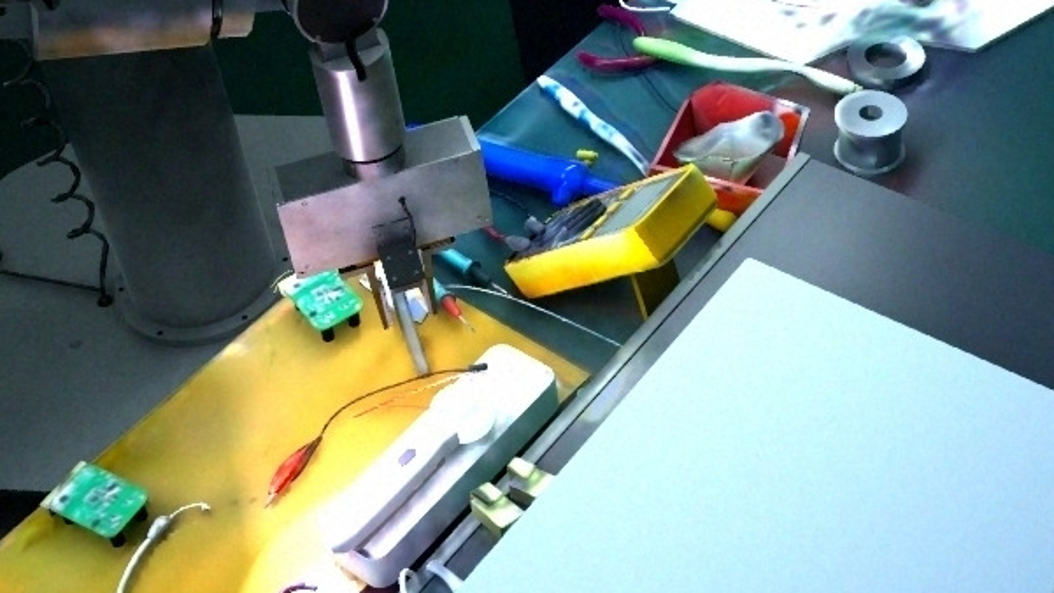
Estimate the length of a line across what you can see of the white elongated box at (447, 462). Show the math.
Actual size ≈ 19.6 cm
Endpoints: (353, 573), (536, 360)
Size in the image = sqrt((536 - 353)^2 + (573 - 360)^2) = 281 px
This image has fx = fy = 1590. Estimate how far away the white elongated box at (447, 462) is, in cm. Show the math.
Distance from the camera = focal length * actual size / size in the image = 1590 * 19.6 / 281 = 110.9 cm
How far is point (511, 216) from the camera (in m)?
1.322
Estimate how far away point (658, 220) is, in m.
1.117
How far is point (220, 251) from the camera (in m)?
1.641
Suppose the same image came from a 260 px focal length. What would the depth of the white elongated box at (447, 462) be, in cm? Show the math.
Distance from the camera = focal length * actual size / size in the image = 260 * 19.6 / 281 = 18.1 cm
